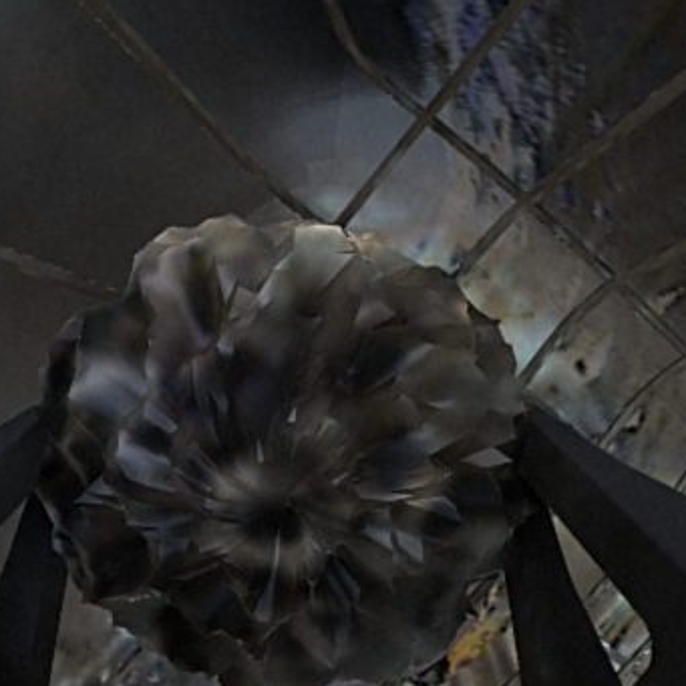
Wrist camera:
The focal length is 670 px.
1. Say whether the steel wool scourer at column 222, row 415 is located less than 4 in from the camera that shot this.
yes
2. Measure how far the steel wool scourer at column 222, row 415 and pixel column 532, row 552 are from each other. Measure in inches. Leave out the unit.
2.2
3. Along the viewing direction, how far away is pixel column 57, row 453, in inches? Leave out the unit.
3.6
4. Which has the lower depth value, pixel column 290, row 626 or pixel column 582, row 427?
pixel column 290, row 626
5. Guess how far pixel column 532, row 552 is from the lens. Measure in inches. Leave out the unit.
4.1
